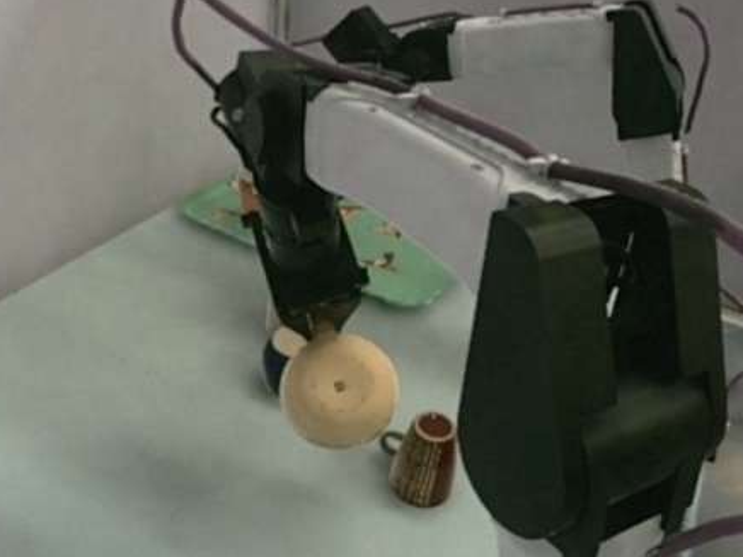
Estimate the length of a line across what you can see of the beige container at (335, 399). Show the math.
True size ≈ 10.0 cm
Endpoints: (317, 446), (361, 337)
Size in pixels = sqrt((361 - 317)^2 + (446 - 337)^2) = 118 px
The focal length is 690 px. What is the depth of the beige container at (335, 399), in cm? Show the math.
Depth = focal length * true size / size in pixels = 690 * 10.0 / 118 = 58.5 cm
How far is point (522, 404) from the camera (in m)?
0.25
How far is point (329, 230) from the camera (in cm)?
46.7
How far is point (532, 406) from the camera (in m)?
0.24
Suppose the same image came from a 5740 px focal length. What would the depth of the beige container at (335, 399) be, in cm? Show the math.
Depth = focal length * true size / size in pixels = 5740 * 10.0 / 118 = 486.4 cm
